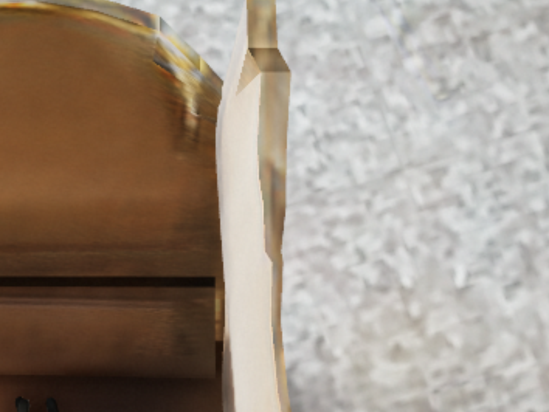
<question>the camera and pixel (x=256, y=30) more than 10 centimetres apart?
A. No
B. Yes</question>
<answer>B</answer>
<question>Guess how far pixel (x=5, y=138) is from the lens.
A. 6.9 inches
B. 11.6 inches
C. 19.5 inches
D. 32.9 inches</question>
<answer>B</answer>
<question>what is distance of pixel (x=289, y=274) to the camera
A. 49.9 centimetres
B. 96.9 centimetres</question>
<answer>A</answer>
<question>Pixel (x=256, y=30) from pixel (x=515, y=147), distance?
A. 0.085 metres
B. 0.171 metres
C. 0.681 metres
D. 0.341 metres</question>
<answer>D</answer>
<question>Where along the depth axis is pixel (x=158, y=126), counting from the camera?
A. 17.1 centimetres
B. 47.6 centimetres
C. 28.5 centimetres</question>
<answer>C</answer>
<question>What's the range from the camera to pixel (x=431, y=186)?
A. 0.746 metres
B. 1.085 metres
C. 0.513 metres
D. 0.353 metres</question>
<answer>C</answer>
